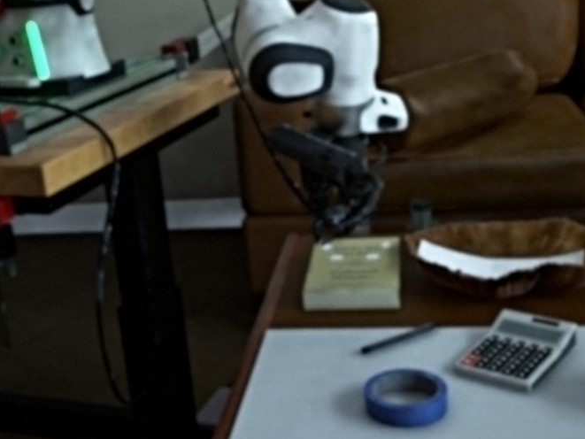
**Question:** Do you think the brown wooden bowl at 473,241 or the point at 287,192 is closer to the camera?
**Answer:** The brown wooden bowl at 473,241.

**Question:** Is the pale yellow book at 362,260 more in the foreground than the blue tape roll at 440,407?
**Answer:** No.

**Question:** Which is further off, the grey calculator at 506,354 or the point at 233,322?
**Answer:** The point at 233,322.

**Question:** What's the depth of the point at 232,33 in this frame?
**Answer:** 1.32 m.

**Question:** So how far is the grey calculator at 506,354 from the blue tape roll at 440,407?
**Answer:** 0.15 m.

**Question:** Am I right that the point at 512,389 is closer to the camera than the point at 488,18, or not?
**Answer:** Yes.

